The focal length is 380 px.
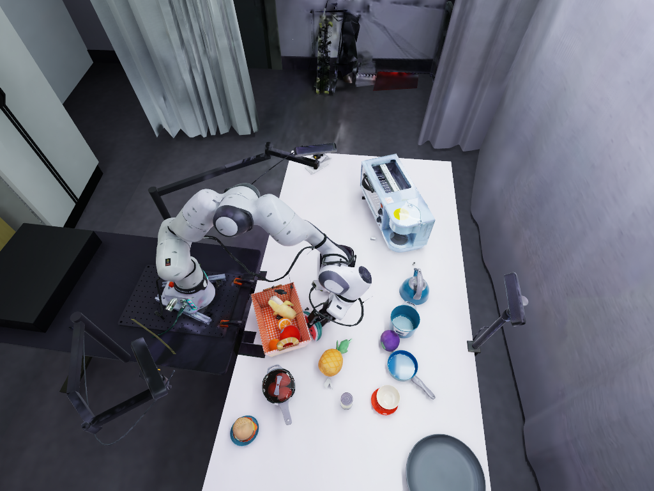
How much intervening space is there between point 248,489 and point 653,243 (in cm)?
151.4

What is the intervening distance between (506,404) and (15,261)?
252.9cm

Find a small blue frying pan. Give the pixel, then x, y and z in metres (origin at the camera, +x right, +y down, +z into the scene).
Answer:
[409, 367], at (0.311, 0.460, 1.420)

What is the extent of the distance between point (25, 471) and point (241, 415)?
1442 mm

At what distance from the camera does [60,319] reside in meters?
1.591

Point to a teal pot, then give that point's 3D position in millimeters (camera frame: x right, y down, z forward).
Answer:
[407, 318], at (329, 298, 1542)

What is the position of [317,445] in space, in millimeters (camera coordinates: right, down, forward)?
(-33, 675, 1265)

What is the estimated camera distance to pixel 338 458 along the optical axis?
48.89 inches

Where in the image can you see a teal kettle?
(418, 295)

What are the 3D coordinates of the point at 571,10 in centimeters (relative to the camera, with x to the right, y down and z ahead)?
(107.9, -103.7, 165.8)

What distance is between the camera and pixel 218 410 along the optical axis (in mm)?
2056

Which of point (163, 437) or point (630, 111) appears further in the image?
point (163, 437)

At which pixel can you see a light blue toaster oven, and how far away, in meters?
(387, 204), 1.640 meters

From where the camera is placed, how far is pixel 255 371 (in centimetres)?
141.6

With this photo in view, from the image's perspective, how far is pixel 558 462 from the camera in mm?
1627

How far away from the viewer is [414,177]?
2042mm

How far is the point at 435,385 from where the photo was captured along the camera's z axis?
1382mm

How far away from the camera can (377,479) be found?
1.206 m

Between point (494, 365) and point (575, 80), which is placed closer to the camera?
point (575, 80)

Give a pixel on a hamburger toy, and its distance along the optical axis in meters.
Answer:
[241, 431], 1.232 meters

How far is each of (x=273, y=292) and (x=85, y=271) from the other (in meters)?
0.929

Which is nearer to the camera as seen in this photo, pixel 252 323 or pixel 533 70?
pixel 252 323
